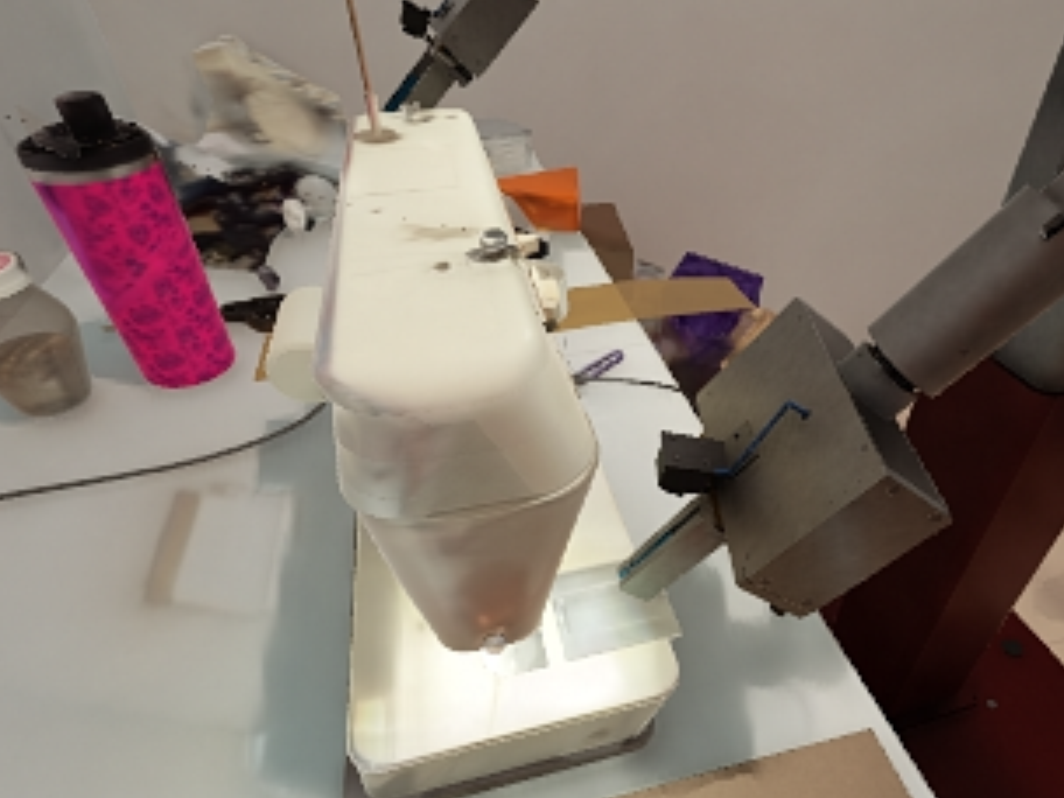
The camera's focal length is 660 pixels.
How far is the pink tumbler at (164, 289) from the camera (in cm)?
59.2
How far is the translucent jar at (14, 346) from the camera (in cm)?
64.4
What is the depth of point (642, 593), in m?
0.393
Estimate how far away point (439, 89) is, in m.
0.611
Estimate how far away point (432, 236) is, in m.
0.310
